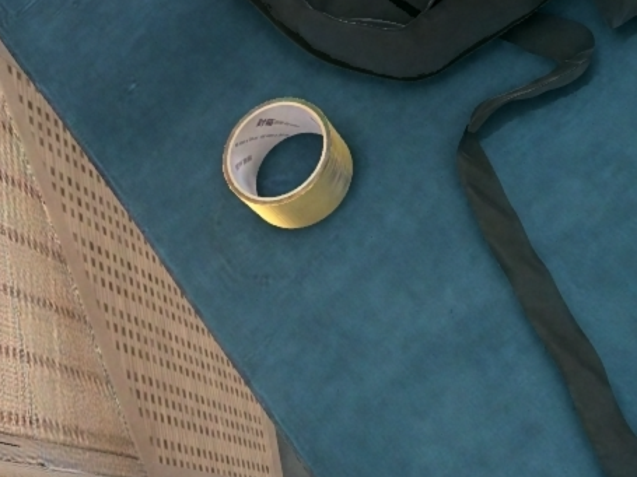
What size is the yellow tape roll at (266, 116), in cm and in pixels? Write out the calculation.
True size ≈ 10.1 cm
Edge pixels: (243, 117), (334, 209)
Size in the image = √((334 - 243)² + (209 - 117)²) = 129 px
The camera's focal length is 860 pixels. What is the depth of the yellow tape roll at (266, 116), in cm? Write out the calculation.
Distance from the camera = focal length × true size / size in the image = 860 × 10.1 / 129 = 67.3 cm
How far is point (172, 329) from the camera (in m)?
1.170
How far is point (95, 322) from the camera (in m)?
0.994
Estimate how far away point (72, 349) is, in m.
0.934
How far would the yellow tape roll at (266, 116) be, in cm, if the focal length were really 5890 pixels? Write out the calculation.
Distance from the camera = focal length × true size / size in the image = 5890 × 10.1 / 129 = 461.2 cm
